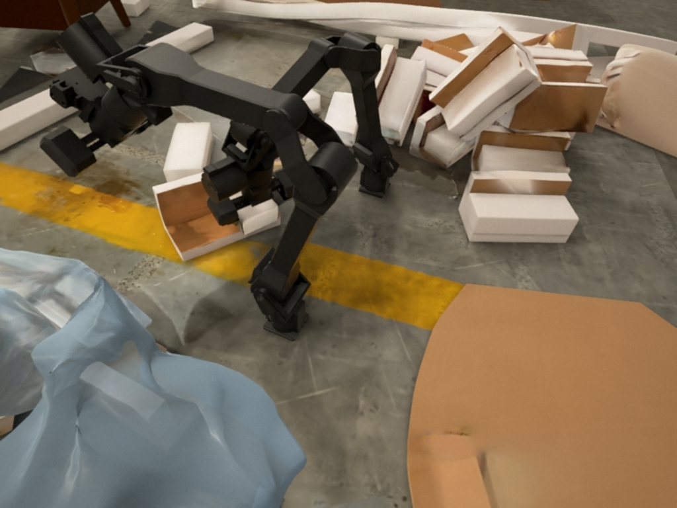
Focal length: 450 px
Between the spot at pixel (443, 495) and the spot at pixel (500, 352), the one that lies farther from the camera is the spot at pixel (500, 352).
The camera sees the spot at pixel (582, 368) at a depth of 79 cm.
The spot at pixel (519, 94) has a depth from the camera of 104 cm.
